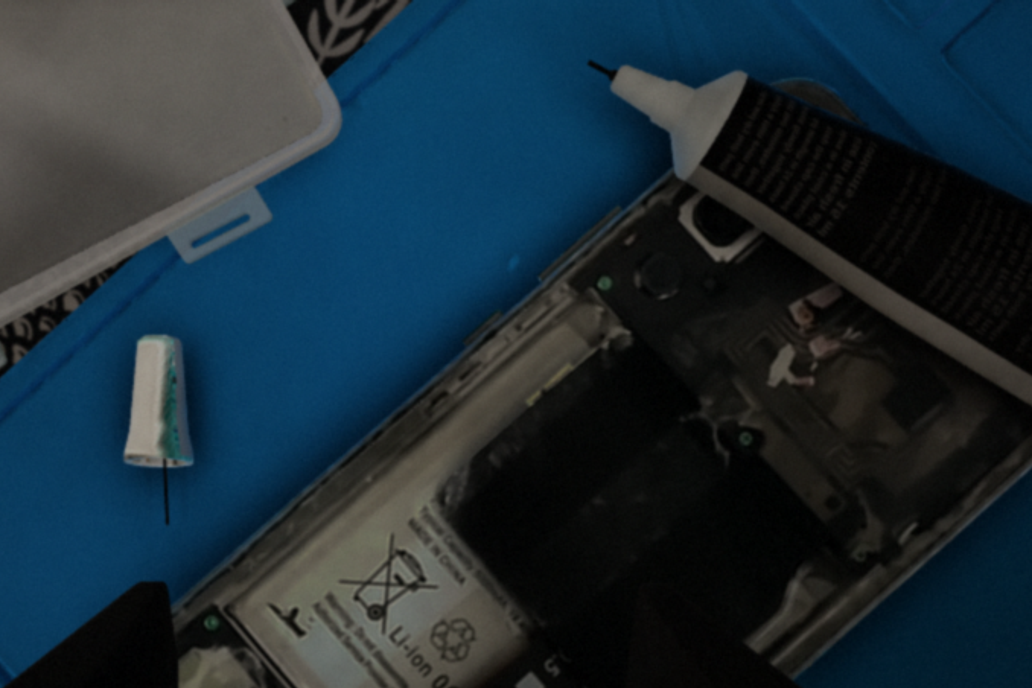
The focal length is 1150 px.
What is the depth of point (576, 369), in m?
0.189
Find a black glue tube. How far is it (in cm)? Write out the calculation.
Location: (987, 276)
Endpoints: (846, 287), (925, 152)
Span in the image = √((925 - 846)² + (287 - 152)²) = 156 px
Real span ≈ 2.4 cm
Distance from the camera = focal length × real span / span in the image = 1150 × 2.4 / 156 = 17.7 cm
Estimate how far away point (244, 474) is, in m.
0.204
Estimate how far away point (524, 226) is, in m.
0.204
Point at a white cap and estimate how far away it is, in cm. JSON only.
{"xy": [160, 446], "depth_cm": 19.2}
